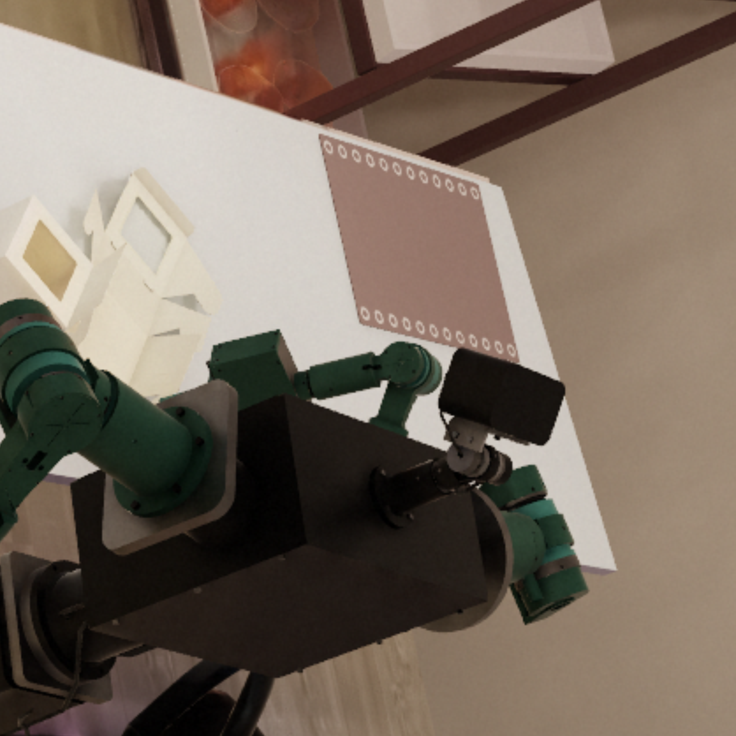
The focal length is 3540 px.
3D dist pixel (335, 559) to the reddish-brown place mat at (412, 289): 1.63 m
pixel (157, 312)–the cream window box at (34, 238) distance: 0.34 m
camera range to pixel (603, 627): 6.18 m
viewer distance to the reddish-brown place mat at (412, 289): 5.11 m
